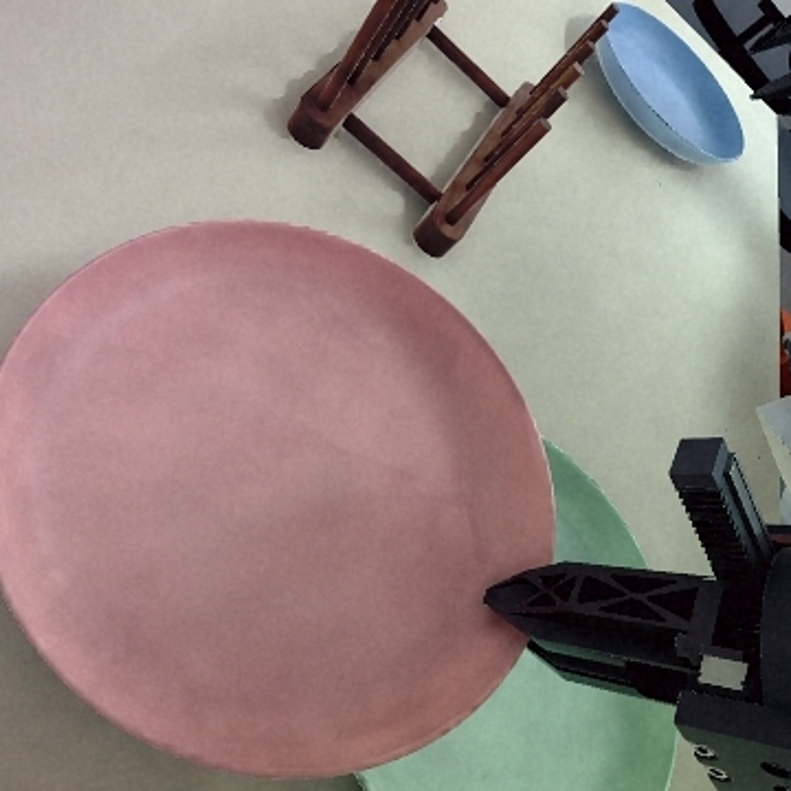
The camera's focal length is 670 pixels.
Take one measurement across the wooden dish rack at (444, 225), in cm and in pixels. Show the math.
Real size ≈ 10.3 cm
Edge pixels: (371, 7), (538, 142)
Size in the image = sqrt((538 - 371)^2 + (142 - 7)^2) = 215 px
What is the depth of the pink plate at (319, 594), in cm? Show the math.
Real size ≈ 18.8 cm
Edge pixels: (55, 290), (476, 711)
Size in the image = sqrt((476 - 55)^2 + (711 - 290)^2) = 595 px
Distance = focal length * real size / size in the image = 670 * 18.8 / 595 = 21.2 cm
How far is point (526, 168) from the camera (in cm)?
49.2
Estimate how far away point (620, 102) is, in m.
0.608
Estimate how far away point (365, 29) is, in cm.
33.0
